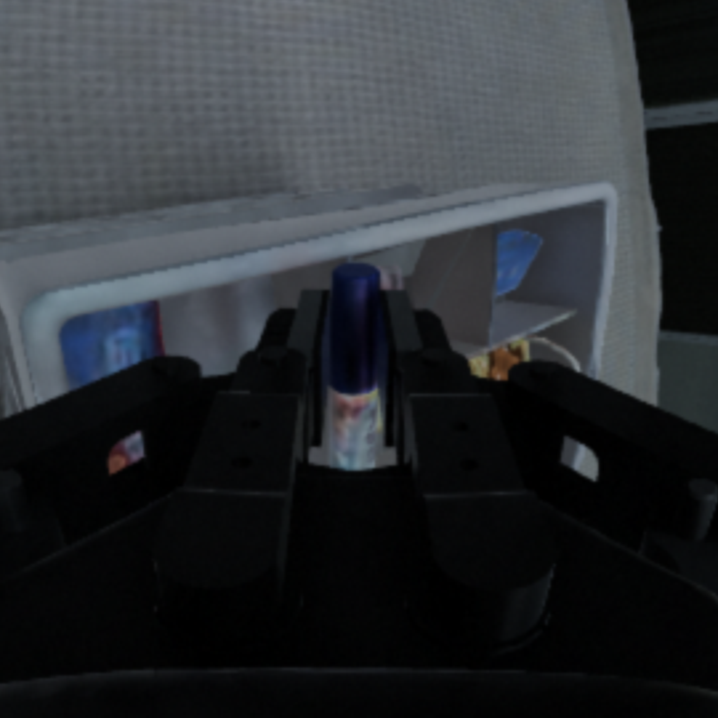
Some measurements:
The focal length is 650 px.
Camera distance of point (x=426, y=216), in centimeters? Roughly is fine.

About 18 cm.

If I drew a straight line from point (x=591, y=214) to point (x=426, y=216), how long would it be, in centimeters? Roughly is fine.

Roughly 9 cm in a straight line.

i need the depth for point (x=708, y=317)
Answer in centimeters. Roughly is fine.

Roughly 142 cm from the viewpoint.

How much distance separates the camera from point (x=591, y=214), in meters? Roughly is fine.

About 0.24 m.

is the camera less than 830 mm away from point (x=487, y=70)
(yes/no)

yes

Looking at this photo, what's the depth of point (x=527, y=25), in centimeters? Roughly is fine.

Around 54 cm.

